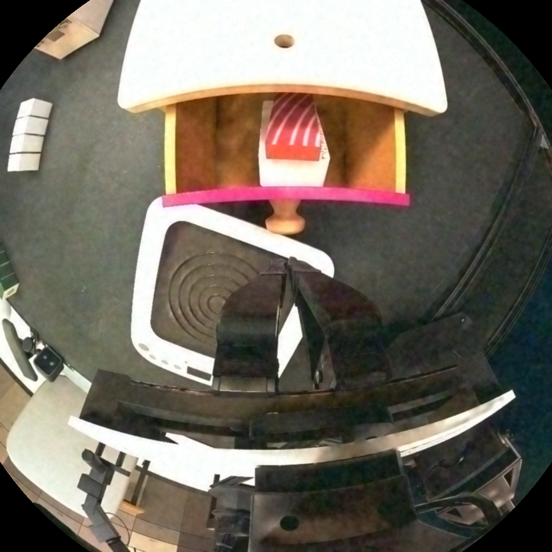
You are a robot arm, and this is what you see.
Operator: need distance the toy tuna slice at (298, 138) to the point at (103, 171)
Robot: About 20.2 cm
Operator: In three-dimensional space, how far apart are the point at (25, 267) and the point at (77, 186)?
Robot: About 19.0 cm
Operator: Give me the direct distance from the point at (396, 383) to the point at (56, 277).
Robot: About 35.9 cm
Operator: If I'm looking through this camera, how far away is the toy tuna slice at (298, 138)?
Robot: About 9.2 cm
